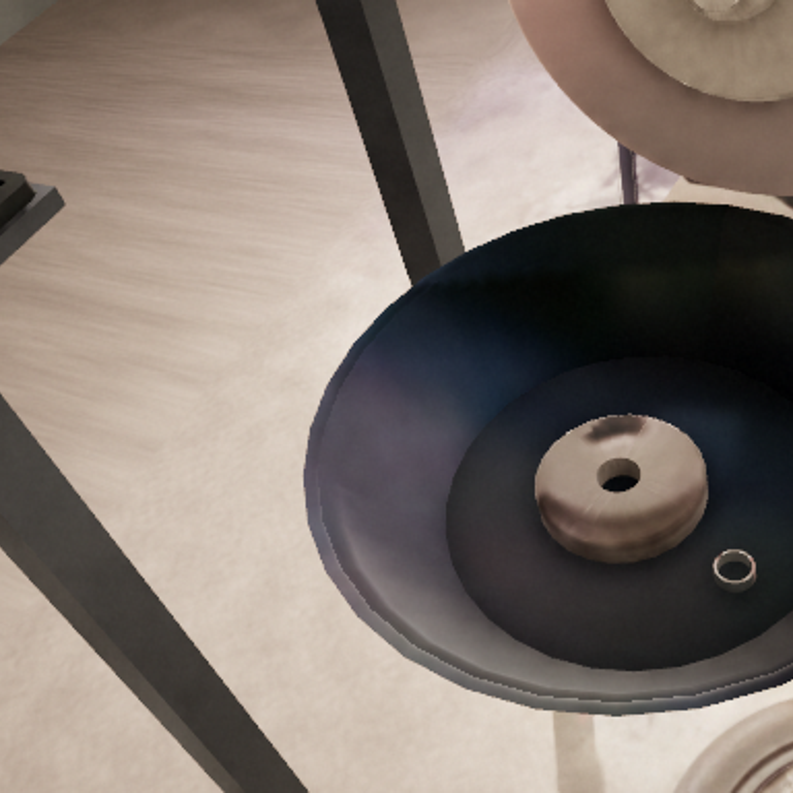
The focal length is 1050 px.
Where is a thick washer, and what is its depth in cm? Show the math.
Location: (678, 513)
Edge pixels: (535, 489), (708, 489)
Span in the image = 708 − 535 = 173 px
Real span ≈ 5.3 cm
Distance from the camera = focal length × real span / span in the image = 1050 × 5.3 / 173 = 32.2 cm
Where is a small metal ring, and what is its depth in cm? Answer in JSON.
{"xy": [730, 552], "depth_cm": 30.5}
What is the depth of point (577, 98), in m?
0.346
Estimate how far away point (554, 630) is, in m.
0.306
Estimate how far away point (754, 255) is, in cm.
34.8
